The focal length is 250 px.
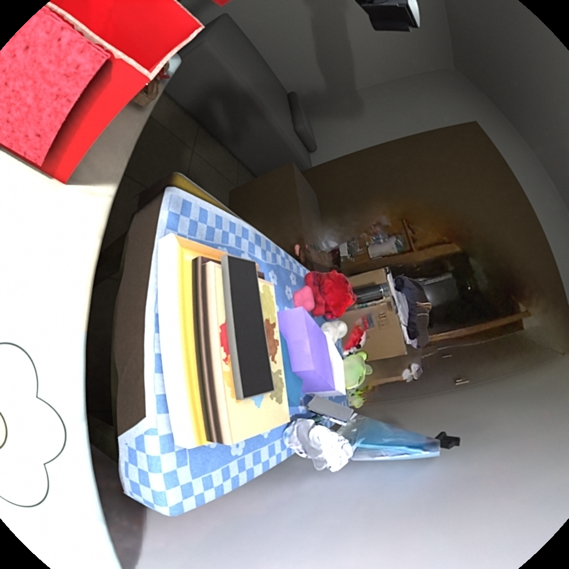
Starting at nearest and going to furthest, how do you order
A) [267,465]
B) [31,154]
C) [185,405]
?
[31,154]
[185,405]
[267,465]

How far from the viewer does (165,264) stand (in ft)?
0.806

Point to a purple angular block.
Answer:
(296,322)

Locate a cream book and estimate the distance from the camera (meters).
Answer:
(236, 413), 0.234 meters

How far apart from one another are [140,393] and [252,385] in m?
0.120

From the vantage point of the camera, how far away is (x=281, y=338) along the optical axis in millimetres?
398

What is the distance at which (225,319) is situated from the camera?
259 millimetres

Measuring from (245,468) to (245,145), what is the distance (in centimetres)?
202.9

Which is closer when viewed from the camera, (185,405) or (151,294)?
(185,405)

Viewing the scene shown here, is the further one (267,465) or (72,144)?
(267,465)

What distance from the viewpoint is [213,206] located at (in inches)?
14.45

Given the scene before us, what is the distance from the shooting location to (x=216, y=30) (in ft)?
3.513

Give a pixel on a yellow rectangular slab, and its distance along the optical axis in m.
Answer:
[181,379], 0.219 m

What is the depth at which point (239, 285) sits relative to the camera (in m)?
0.281

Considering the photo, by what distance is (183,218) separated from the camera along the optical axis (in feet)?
0.996

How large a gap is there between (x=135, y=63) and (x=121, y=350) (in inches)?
10.61

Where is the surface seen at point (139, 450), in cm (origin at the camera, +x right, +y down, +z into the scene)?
(-15.0, 17.1, 19.3)

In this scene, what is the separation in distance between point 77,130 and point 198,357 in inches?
9.04

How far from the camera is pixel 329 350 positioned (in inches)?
18.36

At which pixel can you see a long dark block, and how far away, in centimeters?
(234, 269), 28.0 centimeters

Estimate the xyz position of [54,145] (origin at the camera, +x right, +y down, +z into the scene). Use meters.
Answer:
(-0.171, -0.103, 0.112)
